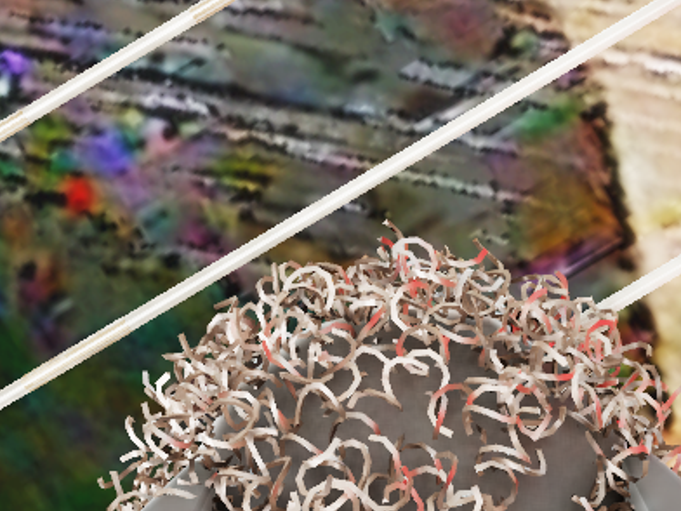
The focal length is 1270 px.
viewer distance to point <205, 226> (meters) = 0.293
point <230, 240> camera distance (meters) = 0.293
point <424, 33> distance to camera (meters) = 0.295
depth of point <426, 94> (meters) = 0.295
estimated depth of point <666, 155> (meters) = 0.288
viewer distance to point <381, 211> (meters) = 0.292
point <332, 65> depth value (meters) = 0.295
